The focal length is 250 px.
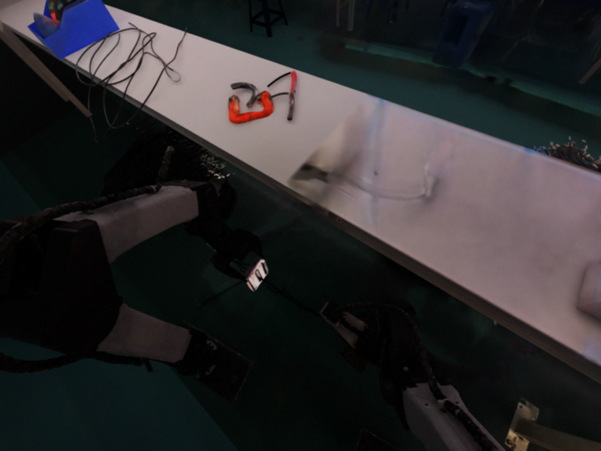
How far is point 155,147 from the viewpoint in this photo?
829 mm

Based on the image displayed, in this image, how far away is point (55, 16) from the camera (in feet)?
2.42

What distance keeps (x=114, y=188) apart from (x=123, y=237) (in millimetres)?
670

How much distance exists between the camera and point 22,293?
22.9cm

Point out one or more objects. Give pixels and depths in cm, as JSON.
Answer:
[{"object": "white slotted block", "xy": [259, 261], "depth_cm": 60.6}]

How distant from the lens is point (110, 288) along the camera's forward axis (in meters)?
0.26

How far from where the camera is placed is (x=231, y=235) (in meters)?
0.53

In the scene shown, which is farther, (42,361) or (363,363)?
(363,363)

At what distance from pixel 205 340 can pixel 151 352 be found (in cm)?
14.2

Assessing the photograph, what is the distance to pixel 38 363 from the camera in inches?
8.95

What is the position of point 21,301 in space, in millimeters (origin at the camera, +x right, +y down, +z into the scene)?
(-256, 70, 224)

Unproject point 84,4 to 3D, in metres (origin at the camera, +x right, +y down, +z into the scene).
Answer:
(-0.646, -0.660, 0.730)

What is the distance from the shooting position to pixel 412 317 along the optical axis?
14.97 inches

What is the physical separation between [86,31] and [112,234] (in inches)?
36.12

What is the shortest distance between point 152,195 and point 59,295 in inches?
6.67

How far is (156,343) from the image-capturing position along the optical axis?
1.206 feet

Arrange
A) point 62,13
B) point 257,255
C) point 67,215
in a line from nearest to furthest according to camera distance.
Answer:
point 67,215 → point 257,255 → point 62,13

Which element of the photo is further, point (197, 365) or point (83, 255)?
point (197, 365)
